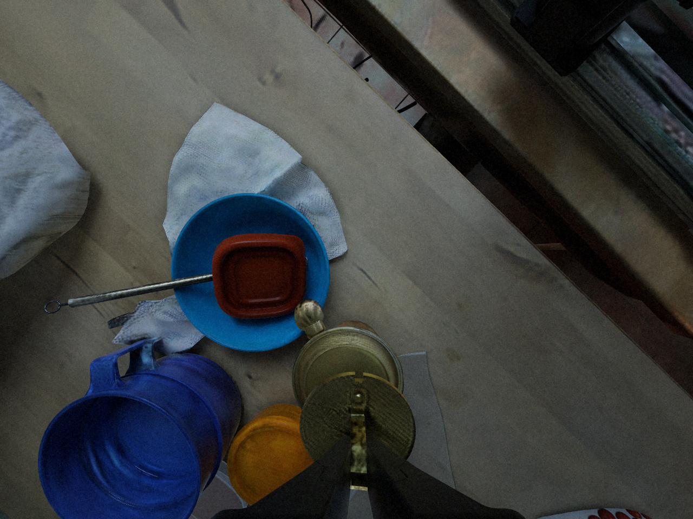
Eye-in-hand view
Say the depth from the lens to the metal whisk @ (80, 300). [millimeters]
184 mm

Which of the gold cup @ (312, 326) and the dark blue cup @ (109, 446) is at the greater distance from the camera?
the dark blue cup

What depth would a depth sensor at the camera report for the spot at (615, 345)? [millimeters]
240 mm

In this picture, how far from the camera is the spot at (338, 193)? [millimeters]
239 mm

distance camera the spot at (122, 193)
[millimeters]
246 mm

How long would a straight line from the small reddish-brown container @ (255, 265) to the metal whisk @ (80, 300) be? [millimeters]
111 mm

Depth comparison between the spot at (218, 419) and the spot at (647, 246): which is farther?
the spot at (647, 246)

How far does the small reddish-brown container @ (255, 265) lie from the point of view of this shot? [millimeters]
210 mm

